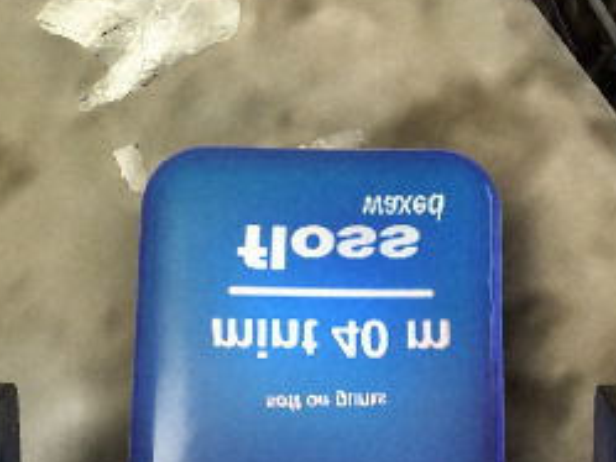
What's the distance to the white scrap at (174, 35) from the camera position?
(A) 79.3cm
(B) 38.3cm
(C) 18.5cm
C
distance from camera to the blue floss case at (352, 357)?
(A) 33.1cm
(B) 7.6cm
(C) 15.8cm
C
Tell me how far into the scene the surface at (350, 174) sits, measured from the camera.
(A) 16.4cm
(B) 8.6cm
A
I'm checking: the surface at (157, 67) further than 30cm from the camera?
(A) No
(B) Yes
A
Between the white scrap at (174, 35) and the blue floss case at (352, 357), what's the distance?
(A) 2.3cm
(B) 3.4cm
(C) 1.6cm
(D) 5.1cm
D
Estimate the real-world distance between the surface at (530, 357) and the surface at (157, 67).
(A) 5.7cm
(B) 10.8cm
A
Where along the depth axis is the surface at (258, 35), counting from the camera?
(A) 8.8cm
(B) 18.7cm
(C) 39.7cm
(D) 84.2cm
B
